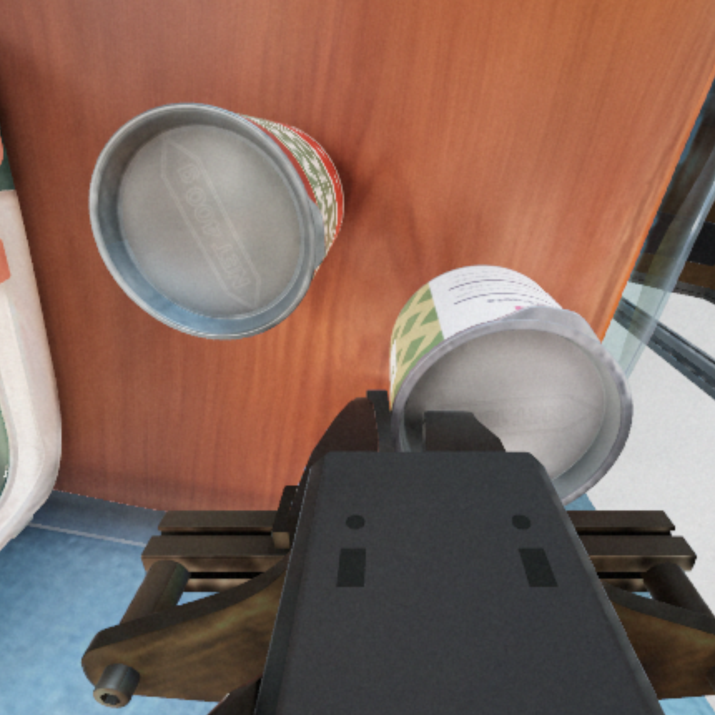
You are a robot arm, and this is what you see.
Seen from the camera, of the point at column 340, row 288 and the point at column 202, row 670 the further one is the point at column 340, row 288.
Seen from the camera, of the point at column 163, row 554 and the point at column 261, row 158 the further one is the point at column 261, row 158.
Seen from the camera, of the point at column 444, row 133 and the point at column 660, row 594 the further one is the point at column 444, row 133.
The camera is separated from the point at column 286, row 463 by 10.6 inches.
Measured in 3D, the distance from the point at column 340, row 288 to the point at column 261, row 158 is 3.8 inches.
